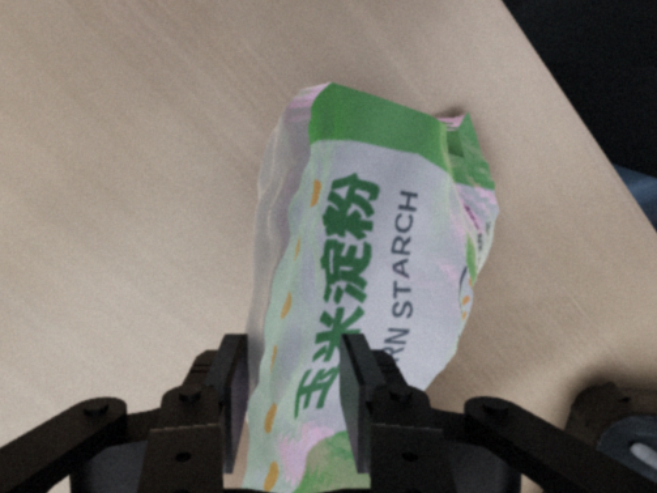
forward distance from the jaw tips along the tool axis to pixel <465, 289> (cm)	6.2
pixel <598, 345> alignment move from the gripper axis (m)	right by 0.198; down by 0.059
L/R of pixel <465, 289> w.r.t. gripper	right
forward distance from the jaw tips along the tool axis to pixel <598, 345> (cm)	17.1
